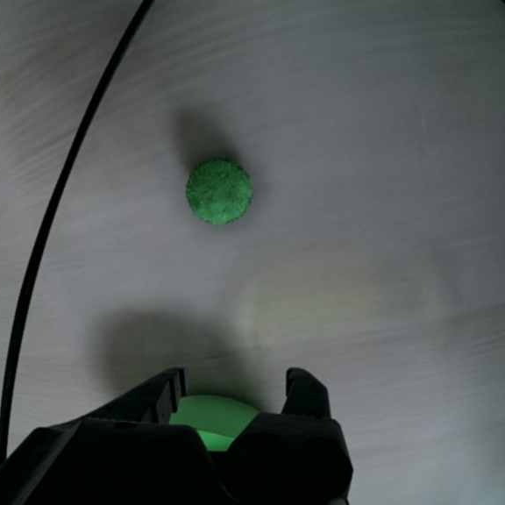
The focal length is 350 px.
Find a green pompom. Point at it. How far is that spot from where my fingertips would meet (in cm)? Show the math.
Where the fingertips would meet: at (223, 373), depth ≈ 12.9 cm
Green pompom: at (210, 202), depth ≈ 13.1 cm
Forward = object depth − fingertip depth = 13.1 − 12.9 = 0.2 cm
Right of the fingertips ≈ -0.5 cm
Down from the fingertips ≈ -6.6 cm
Distance = √(forward² + right² + down²) = √(0.2² + (-0.5)² + (-6.6)²) = 6.6 cm
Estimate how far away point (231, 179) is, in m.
0.131
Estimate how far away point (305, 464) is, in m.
0.044
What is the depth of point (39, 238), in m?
0.085
